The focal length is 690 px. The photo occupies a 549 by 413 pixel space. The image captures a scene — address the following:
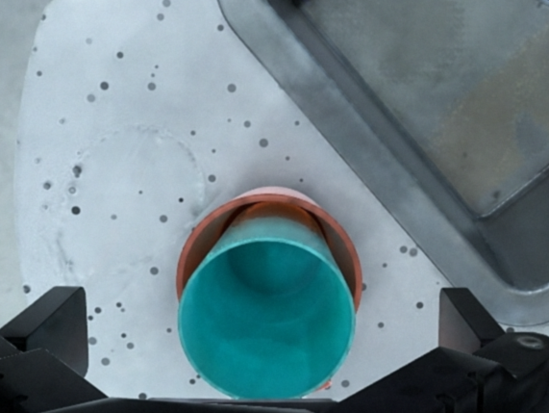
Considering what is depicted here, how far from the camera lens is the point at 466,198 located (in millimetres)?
317

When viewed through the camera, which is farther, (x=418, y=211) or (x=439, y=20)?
(x=439, y=20)

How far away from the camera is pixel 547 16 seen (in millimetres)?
296

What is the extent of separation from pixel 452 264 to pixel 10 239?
27.96 inches

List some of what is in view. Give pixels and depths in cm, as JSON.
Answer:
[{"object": "teal cup", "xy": [240, 305], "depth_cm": 24.0}]

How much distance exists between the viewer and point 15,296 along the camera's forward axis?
2.850 ft

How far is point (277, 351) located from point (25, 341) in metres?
0.100

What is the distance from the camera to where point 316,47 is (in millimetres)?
264

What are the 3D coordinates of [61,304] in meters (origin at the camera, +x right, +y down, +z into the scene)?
(-0.046, 0.021, 0.152)

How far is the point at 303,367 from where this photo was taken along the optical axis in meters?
0.205

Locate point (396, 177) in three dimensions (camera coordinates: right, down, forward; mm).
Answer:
(44, -10, 247)

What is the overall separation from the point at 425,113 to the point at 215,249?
15.5 cm

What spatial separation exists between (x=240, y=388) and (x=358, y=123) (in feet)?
0.329

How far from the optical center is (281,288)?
25.4cm

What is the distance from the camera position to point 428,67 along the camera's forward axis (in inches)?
11.94

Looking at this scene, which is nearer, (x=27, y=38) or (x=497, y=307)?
(x=497, y=307)

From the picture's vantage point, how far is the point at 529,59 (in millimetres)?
301

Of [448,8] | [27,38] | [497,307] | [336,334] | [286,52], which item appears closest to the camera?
[336,334]
